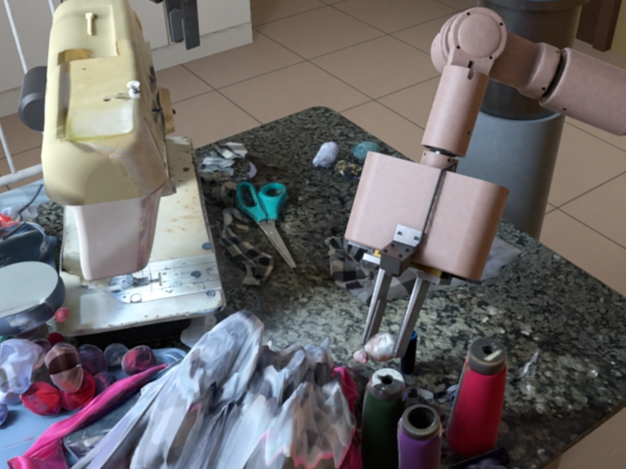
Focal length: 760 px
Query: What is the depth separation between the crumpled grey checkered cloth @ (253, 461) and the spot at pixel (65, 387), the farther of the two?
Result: 14.7 centimetres.
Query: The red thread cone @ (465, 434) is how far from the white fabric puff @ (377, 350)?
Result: 11.8 centimetres.
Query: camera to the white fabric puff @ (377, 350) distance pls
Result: 78.0 centimetres.
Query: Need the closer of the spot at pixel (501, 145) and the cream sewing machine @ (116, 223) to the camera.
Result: The cream sewing machine @ (116, 223).
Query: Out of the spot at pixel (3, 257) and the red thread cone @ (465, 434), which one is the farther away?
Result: The spot at pixel (3, 257).
